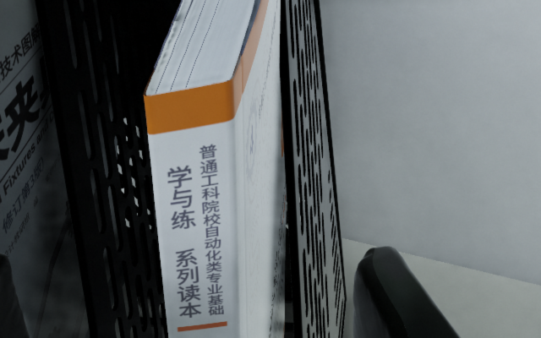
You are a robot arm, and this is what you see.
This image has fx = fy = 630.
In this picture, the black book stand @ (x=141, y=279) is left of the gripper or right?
left
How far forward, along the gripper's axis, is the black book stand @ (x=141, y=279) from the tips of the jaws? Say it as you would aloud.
one hundred forty-nine millimetres
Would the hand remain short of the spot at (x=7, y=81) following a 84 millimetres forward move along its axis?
yes
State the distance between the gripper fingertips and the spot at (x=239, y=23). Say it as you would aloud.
forty-six millimetres
